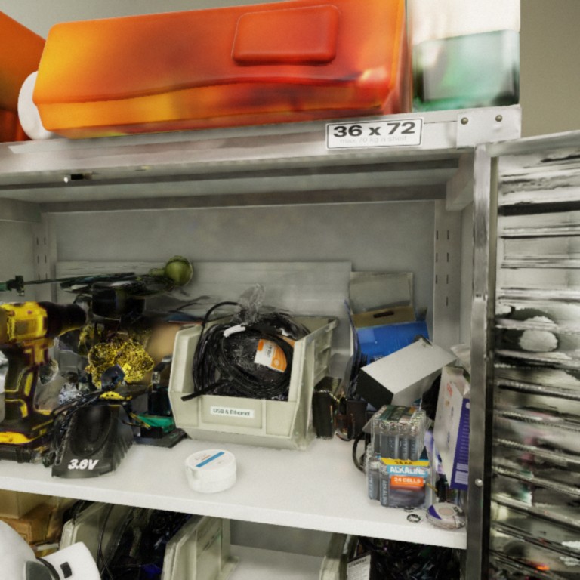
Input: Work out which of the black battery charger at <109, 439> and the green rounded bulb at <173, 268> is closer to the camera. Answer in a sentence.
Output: Measured from the camera, the closer of the black battery charger at <109, 439> and the green rounded bulb at <173, 268> is the black battery charger.
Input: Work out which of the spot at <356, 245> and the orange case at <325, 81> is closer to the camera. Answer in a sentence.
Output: Measured from the camera, the closer of the spot at <356, 245> and the orange case at <325, 81> is the orange case at <325, 81>.
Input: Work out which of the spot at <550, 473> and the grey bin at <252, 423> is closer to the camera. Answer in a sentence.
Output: Measured from the camera, the closer of the spot at <550, 473> and the grey bin at <252, 423> is the spot at <550, 473>.
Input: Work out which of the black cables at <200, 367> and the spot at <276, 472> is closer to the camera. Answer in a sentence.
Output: Measured from the camera, the closer of the black cables at <200, 367> and the spot at <276, 472> is the spot at <276, 472>.
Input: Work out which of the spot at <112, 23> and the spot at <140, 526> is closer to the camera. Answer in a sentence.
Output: Measured from the camera, the closer of the spot at <112, 23> and the spot at <140, 526> is the spot at <112, 23>.
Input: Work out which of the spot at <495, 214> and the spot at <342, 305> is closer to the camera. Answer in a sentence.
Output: Measured from the camera, the closer of the spot at <495, 214> and the spot at <342, 305> is the spot at <495, 214>.
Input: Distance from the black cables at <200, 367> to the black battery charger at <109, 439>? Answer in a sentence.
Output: The distance of the black battery charger at <109, 439> from the black cables at <200, 367> is about 174mm.
